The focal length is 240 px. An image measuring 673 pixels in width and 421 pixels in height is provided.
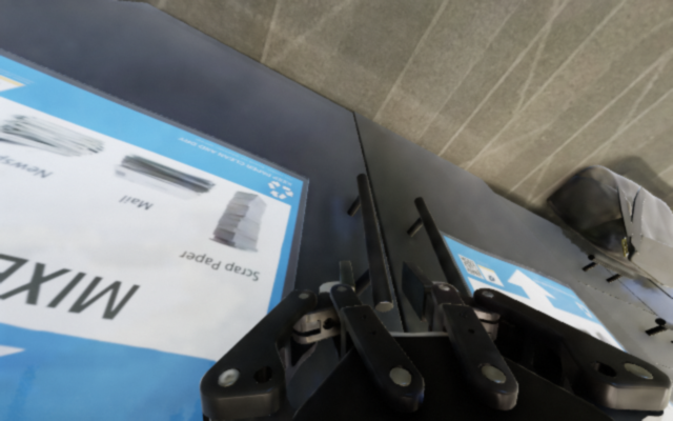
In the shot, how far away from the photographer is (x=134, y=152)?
179mm

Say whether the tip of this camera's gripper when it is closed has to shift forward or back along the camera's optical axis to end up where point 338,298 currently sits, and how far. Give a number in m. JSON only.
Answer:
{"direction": "back", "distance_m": 0.058}

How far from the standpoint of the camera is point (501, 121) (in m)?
0.67

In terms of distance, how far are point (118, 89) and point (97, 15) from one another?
210 millimetres

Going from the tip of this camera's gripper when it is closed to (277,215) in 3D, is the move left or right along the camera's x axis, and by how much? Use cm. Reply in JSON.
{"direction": "left", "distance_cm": 7.6}

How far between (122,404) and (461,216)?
0.45 meters

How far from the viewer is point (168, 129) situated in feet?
0.71

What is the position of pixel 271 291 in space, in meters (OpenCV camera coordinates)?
(-0.040, 0.050, 0.151)

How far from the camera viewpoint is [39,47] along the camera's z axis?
0.22 m

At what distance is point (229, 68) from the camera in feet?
1.36

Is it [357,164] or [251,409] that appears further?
[357,164]

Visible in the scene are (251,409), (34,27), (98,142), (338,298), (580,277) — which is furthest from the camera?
(580,277)

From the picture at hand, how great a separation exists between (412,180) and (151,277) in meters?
0.40

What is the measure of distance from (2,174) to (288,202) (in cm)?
16.2

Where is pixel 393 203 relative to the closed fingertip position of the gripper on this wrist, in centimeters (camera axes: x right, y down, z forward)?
(5.1, -5.3, 16.3)

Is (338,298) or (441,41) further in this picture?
(441,41)

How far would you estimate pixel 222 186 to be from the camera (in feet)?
0.64

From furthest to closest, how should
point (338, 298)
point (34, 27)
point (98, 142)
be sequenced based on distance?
1. point (34, 27)
2. point (98, 142)
3. point (338, 298)

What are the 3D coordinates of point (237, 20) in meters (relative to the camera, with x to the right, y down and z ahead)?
(-0.215, -0.410, 0.524)

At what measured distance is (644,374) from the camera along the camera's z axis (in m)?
0.07

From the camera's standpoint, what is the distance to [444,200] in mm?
438

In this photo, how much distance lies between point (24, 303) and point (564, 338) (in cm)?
20.6

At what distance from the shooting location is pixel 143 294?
0.12 m

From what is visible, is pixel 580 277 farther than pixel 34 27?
Yes

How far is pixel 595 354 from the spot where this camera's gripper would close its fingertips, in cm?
10.6

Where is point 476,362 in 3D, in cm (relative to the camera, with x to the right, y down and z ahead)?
(4.0, 4.3, 6.9)

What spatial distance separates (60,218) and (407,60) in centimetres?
65.4
